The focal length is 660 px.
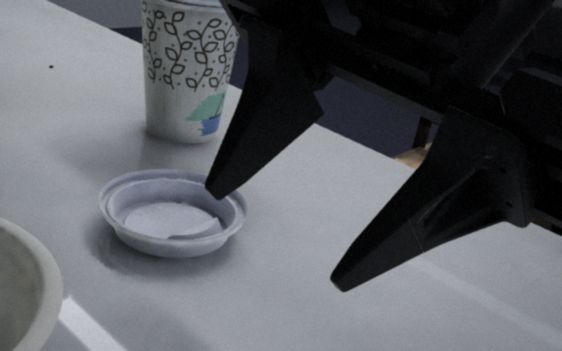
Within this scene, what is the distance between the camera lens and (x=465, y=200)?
0.827 ft

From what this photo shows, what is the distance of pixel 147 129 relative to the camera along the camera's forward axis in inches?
21.70

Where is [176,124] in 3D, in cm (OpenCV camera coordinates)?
(-8.3, -4.1, 53.1)

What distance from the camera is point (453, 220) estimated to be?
0.821 ft

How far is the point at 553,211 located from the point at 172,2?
333mm

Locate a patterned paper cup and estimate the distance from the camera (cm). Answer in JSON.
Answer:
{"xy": [186, 93], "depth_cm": 51.8}

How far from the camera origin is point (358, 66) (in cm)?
28.7

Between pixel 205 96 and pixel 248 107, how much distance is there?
0.245 m

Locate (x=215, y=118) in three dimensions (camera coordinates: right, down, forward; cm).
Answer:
(-5.4, -4.7, 54.7)

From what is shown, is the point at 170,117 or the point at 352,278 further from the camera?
the point at 170,117

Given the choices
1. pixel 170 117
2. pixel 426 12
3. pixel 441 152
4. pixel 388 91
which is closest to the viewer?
pixel 441 152

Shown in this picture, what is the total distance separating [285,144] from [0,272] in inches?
5.45

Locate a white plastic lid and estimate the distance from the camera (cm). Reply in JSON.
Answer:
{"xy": [154, 199], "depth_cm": 44.3}

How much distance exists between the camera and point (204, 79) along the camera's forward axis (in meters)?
0.516

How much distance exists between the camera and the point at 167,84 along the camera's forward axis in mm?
516

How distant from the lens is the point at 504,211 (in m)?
0.255

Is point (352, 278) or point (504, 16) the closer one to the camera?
point (352, 278)

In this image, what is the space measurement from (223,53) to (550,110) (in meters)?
0.339

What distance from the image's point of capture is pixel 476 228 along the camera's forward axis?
0.843 ft
